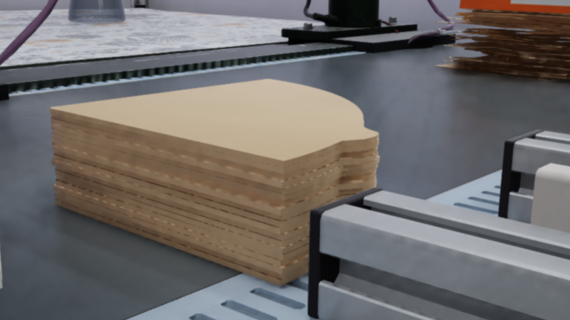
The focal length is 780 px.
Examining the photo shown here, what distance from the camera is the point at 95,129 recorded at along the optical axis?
27.6 cm

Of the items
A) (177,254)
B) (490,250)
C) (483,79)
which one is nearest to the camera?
(490,250)

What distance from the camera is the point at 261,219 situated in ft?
0.749

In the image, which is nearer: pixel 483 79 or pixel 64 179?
pixel 64 179

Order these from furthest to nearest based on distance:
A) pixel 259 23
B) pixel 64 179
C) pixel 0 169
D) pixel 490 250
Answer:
pixel 259 23
pixel 0 169
pixel 64 179
pixel 490 250

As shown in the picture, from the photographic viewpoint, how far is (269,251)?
0.229m

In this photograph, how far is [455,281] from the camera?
0.176m

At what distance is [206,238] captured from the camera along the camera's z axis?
24.6cm

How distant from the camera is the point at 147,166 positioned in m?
0.261

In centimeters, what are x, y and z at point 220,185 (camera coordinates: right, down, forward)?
(-2.0, 0.8, 23.9)

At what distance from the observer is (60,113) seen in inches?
11.33

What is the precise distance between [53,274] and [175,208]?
43mm

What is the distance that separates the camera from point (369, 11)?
0.943 m

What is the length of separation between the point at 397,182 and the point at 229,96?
0.083 metres

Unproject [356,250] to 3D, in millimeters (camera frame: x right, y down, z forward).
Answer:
(18, 22, 193)

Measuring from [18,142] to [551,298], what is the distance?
0.315 m

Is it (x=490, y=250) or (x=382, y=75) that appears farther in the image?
(x=382, y=75)

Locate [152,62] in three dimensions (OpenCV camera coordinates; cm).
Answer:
(-11.6, -8.5, 69.0)

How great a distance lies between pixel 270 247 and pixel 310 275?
0.026 meters

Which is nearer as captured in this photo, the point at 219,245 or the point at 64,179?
the point at 219,245

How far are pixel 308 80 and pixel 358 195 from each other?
43.8 cm

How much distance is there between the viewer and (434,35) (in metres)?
0.919

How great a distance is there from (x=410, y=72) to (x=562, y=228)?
1.709 feet
